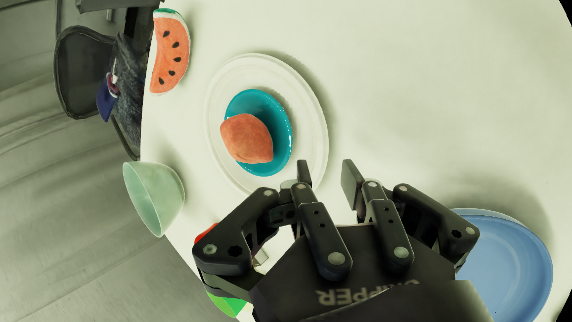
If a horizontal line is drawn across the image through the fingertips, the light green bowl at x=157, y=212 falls below it.
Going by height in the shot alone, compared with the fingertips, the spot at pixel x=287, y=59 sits higher.
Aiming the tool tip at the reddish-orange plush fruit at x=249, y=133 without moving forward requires 6.1 cm left and 1.2 cm up.
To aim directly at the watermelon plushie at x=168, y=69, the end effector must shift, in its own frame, up.
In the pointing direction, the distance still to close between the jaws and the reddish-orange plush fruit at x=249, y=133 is 4.7 cm.
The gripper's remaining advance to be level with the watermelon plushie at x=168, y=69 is 14.6 cm.
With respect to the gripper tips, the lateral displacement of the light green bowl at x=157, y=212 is 23.7 cm left.
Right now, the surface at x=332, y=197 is 7.5 cm from the gripper tips.
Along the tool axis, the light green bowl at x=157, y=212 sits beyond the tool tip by 12.4 cm.
